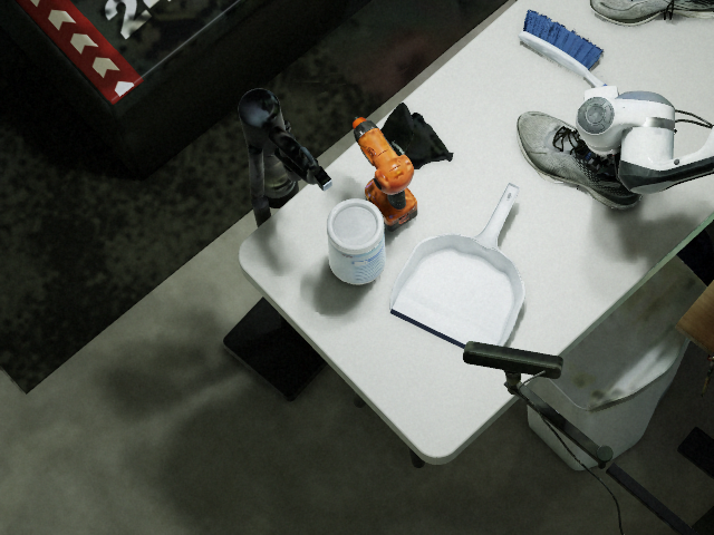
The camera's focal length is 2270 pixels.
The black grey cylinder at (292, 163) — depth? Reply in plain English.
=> About 4.34 metres.
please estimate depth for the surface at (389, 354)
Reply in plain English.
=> Maybe 4.46 metres.
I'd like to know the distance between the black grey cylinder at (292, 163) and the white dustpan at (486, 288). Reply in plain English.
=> Around 0.47 metres, point to point.
